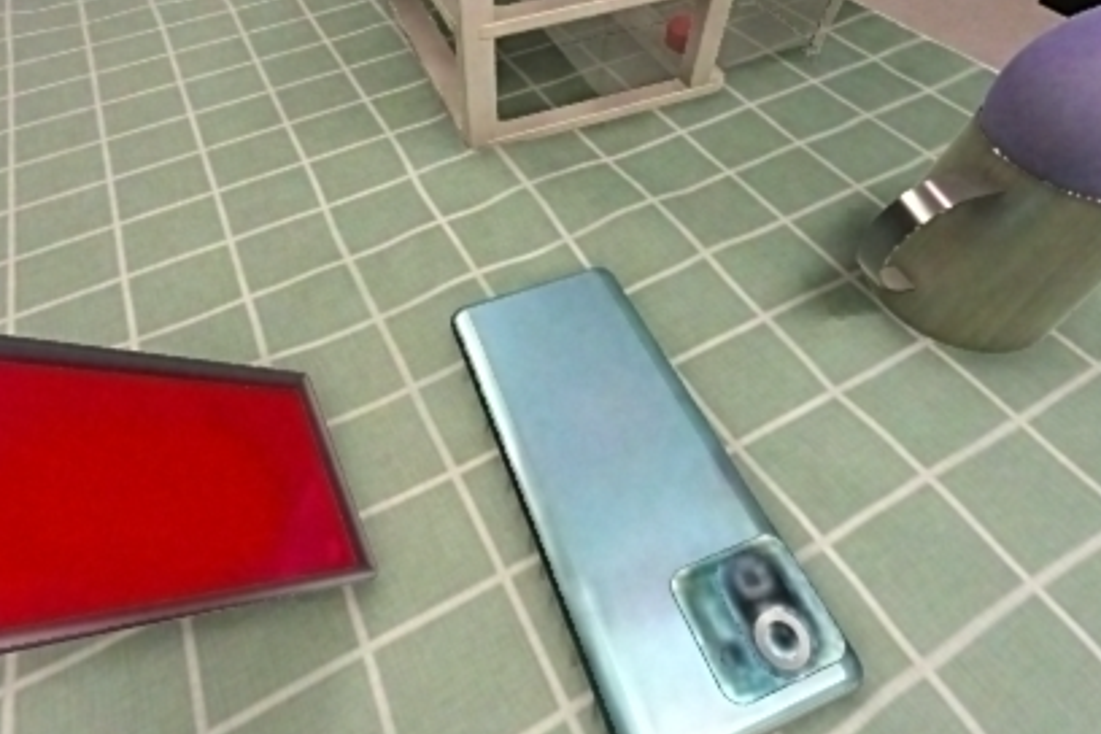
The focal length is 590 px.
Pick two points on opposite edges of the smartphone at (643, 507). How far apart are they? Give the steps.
Real size ~ 7.2 cm
Opposite edges: (540, 558), (733, 463)
Size in the image = sqrt((733 - 540)**2 + (558 - 463)**2) = 215 px
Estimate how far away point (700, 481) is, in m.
0.193
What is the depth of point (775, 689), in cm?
15.7
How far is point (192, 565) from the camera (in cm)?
15.0
